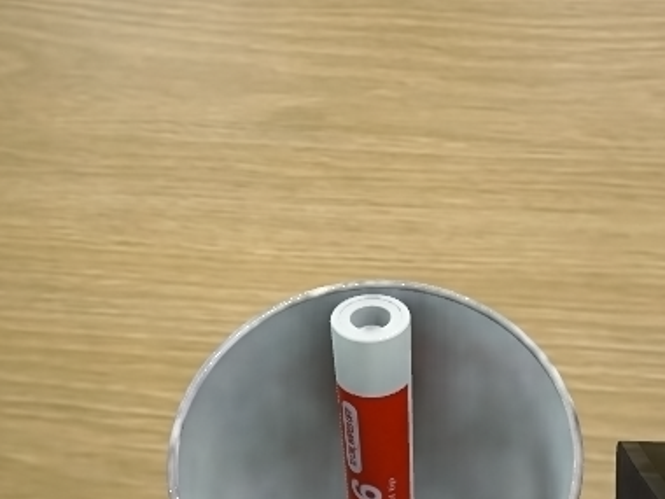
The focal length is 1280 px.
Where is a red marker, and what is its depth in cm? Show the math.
Position in the image: (371, 461)
Edges: (343, 451), (412, 450)
Size in the image = sqrt((412 - 343)^2 + (451 - 450)^2) = 69 px
Actual size: about 1.7 cm
Distance from the camera = focal length * actual size / size in the image = 1280 * 1.7 / 69 = 31.5 cm
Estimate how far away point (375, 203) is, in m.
0.47
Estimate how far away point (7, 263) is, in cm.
46.2
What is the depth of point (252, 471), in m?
0.33
